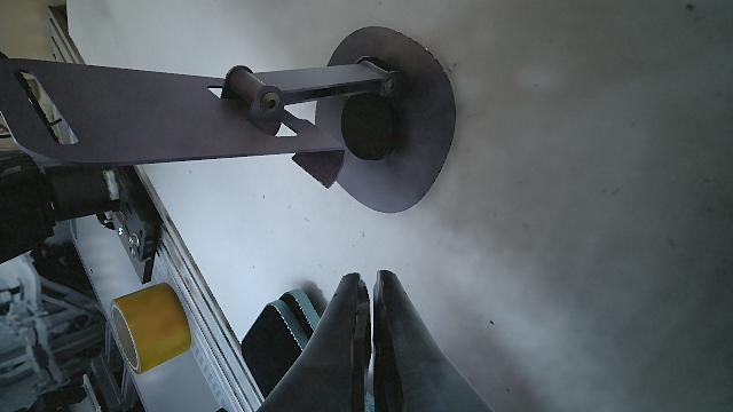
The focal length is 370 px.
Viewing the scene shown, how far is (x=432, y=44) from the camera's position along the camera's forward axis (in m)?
0.15

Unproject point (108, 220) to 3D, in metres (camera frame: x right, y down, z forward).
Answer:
(-0.361, 0.020, 0.512)

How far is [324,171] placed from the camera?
0.428 feet

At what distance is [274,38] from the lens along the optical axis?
0.21m

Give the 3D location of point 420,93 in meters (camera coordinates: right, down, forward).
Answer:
(0.023, -0.048, 0.155)

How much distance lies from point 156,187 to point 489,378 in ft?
1.28

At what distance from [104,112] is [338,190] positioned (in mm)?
128

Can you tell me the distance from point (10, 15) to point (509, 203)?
0.72 meters

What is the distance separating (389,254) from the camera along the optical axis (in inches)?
7.50

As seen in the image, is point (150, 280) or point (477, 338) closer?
point (477, 338)

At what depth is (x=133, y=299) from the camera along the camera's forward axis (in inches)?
16.22

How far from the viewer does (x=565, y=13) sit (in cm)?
11.6

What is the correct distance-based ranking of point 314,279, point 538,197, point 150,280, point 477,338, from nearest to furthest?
point 538,197, point 477,338, point 314,279, point 150,280

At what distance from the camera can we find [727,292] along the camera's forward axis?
10.5cm

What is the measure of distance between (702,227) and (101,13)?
20.97 inches

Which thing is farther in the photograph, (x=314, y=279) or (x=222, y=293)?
(x=222, y=293)

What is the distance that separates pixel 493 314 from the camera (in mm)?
158
